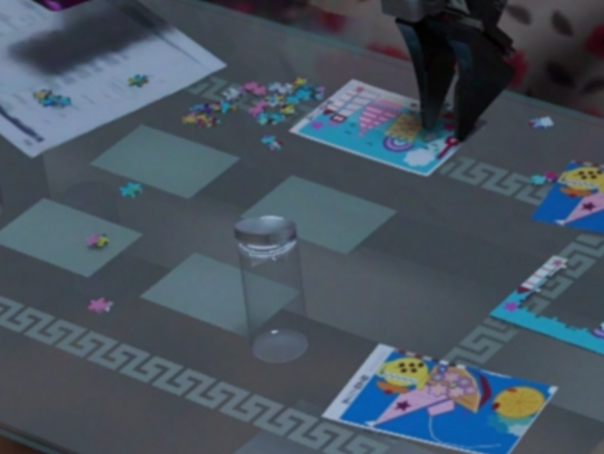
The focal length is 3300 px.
Input: how far away is the clear jar @ <267, 273> from the camera in this shot
Roughly is fine.
Output: 278 cm
Input: Point <311, 29> is further than the blue picture card @ <425, 409> by how much? Roughly is fine.
Output: 70 cm
Input: So how far away from us is point <140, 58> in this picture? Roughly is fine.
Output: 328 cm
Input: Point <448, 400> — depth? Roughly is fine.
Output: 277 cm
